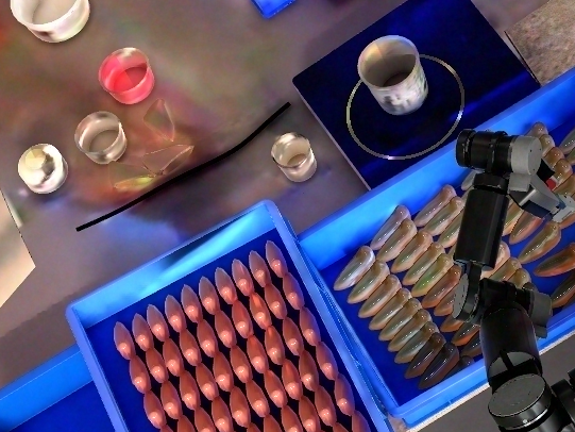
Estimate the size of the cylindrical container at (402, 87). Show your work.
Real size ≈ 14.3 cm
Edge pixels: (380, 37), (403, 114)
Size in the image = √((403 - 380)² + (114 - 37)²) = 80 px
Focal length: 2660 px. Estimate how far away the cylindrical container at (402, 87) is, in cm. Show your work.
Depth = focal length × real size / size in the image = 2660 × 14.3 / 80 = 475.5 cm
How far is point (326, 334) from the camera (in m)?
4.48
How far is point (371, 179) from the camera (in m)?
4.67
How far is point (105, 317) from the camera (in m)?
4.62
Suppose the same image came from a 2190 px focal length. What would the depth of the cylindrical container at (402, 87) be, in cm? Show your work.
Depth = focal length × real size / size in the image = 2190 × 14.3 / 80 = 391.5 cm
